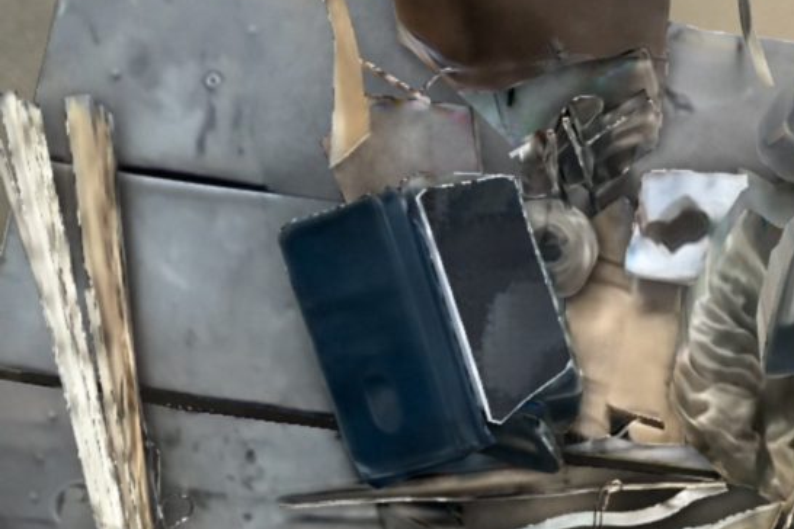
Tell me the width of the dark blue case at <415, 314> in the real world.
The width across the dark blue case at <415, 314> works out to 0.166 m.
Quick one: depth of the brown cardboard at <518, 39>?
Along the camera's viewing axis, the brown cardboard at <518, 39> is 0.893 m out.
